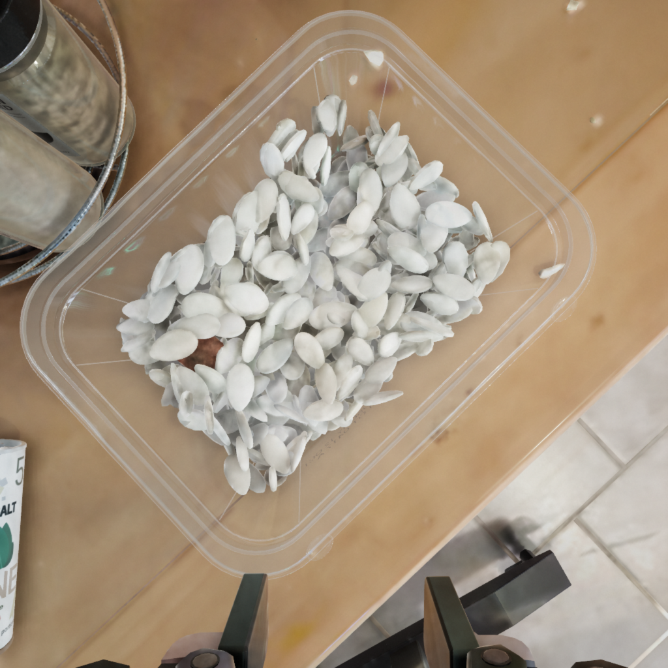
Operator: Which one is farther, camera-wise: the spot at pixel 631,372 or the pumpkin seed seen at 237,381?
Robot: spot at pixel 631,372
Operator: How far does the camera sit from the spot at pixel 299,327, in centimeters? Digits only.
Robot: 23.1
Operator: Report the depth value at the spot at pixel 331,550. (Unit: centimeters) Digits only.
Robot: 24.7
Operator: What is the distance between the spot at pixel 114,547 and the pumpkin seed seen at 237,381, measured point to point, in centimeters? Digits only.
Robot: 11.3
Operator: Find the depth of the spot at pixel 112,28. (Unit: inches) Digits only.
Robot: 8.5
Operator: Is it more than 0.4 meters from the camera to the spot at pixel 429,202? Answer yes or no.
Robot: No.
